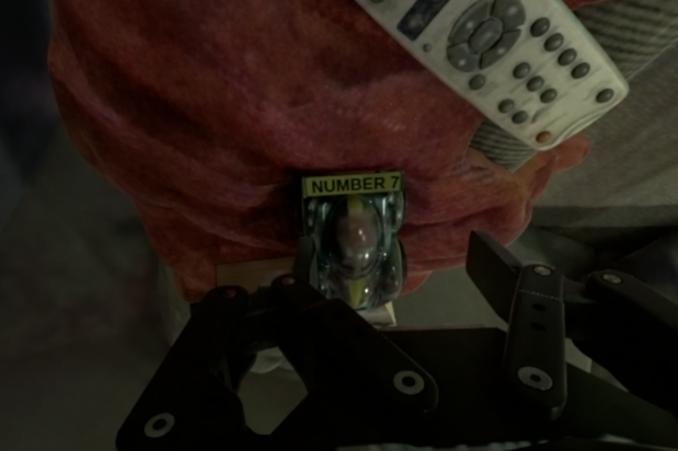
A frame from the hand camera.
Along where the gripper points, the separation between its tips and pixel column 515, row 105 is two centimetres.
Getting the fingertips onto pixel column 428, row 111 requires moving two centimetres right, six centimetres up and three centimetres forward.
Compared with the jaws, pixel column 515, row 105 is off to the right.
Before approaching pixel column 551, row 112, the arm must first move eight centimetres right and six centimetres up.
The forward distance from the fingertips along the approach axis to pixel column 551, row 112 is two centimetres.
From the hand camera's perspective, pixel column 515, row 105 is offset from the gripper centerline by six centimetres up.
